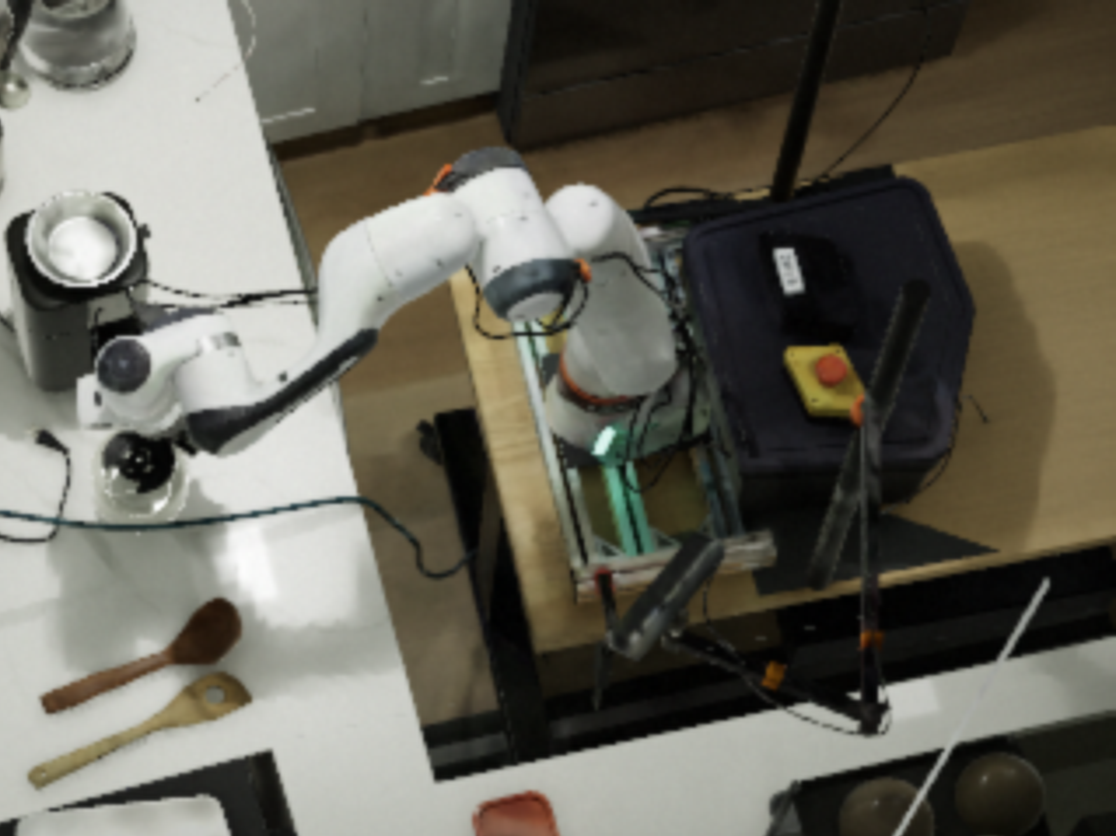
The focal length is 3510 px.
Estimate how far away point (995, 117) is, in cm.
581.0
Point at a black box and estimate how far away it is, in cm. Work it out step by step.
Position in the image: (788, 278)
Edge pixels: (790, 234), (822, 339)
Apparent size = √((822 - 790)² + (339 - 234)²) = 110 px
Physical size ≈ 14.5 cm
Distance from the camera = focal length · physical size / apparent size = 3510 · 14.5 / 110 = 462.7 cm
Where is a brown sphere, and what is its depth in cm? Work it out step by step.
Position in the image: (1005, 809)
Edge pixels: (969, 766), (1031, 828)
Apparent size = √((1031 - 969)² + (828 - 766)²) = 88 px
Physical size ≈ 10.2 cm
Distance from the camera = focal length · physical size / apparent size = 3510 · 10.2 / 88 = 406.8 cm
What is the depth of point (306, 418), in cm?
460.3
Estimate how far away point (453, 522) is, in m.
5.537
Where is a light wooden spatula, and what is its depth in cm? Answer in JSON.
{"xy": [183, 711], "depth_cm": 444.0}
